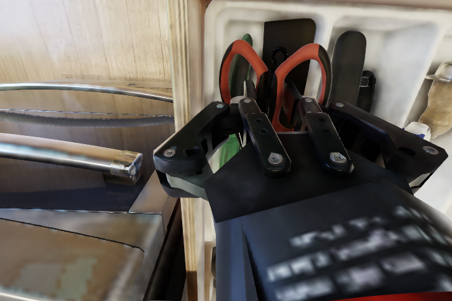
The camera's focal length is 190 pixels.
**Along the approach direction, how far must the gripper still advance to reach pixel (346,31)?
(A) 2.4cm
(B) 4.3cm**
B

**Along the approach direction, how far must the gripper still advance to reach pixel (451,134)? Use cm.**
1.0cm.

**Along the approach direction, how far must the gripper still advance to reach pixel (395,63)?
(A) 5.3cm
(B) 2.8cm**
B

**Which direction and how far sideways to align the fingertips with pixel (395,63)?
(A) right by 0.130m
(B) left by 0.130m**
A

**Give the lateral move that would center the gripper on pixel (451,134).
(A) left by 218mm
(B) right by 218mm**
B

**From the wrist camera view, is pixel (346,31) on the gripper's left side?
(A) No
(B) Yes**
A

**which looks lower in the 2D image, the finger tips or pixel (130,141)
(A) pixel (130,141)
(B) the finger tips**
A

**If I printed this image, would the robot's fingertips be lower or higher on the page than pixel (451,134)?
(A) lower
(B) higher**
B

